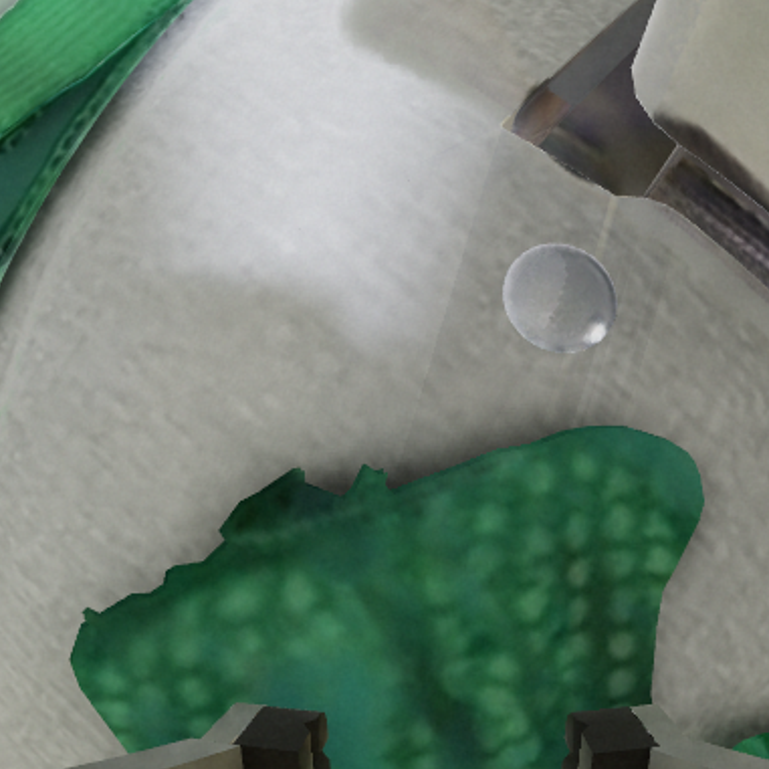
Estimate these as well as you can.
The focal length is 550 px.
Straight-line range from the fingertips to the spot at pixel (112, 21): 8.6 inches.
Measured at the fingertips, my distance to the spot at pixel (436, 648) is 0.9 inches.
